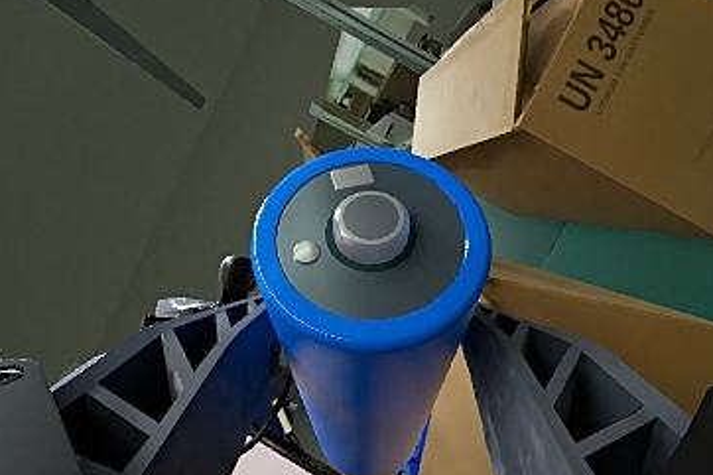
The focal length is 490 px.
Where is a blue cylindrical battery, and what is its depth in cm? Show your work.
Position in the image: (341, 267)
Edge pixels: (252, 259), (458, 348)
Size in pixels = √((458 - 252)² + (348 - 259)²) = 224 px
Physical size ≈ 3.8 cm
Distance = focal length · physical size / size in pixels = 490 · 3.8 / 224 = 8.3 cm
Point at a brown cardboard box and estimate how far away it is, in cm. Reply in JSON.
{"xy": [650, 105], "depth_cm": 43.2}
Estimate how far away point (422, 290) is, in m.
0.075
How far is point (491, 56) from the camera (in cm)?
48.8
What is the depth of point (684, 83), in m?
0.433
